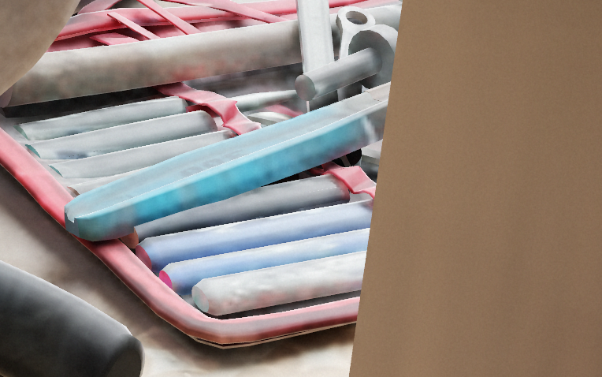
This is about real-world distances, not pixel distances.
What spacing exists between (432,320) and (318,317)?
0.65 meters

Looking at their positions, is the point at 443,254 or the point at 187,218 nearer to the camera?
the point at 443,254

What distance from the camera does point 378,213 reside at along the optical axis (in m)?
0.57

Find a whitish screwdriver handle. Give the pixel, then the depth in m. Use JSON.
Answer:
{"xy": [299, 285], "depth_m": 1.242}

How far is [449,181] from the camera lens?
562 mm

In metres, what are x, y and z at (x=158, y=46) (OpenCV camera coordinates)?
(-0.060, -0.060, 1.388)

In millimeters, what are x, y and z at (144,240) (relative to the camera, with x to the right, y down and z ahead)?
(-60, 20, 1264)

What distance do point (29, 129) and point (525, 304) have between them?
2.633ft

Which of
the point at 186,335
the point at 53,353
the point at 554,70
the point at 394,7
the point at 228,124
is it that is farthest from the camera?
the point at 394,7

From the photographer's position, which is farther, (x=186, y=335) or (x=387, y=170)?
(x=186, y=335)

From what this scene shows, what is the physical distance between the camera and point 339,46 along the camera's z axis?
1.44 m

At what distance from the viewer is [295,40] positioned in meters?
1.42

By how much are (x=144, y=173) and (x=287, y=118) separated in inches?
4.57

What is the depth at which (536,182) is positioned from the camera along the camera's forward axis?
0.55 m

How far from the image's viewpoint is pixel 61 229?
4.258ft

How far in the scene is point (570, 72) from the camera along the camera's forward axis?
0.54m

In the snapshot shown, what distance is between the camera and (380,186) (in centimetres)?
57.0

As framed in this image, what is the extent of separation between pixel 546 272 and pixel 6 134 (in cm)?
79.7

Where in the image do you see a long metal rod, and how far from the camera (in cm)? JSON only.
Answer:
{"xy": [260, 42], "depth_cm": 141.3}

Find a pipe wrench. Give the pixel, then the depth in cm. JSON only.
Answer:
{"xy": [282, 148], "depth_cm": 130.5}
